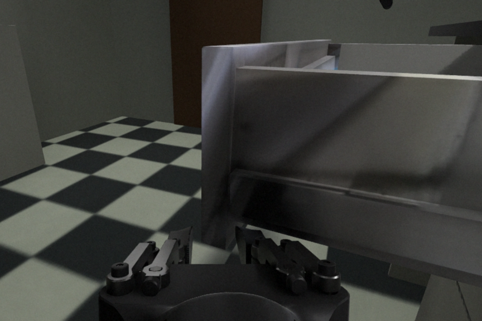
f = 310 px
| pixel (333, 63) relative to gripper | right by 21.0 cm, up by 19.6 cm, forward by 29.7 cm |
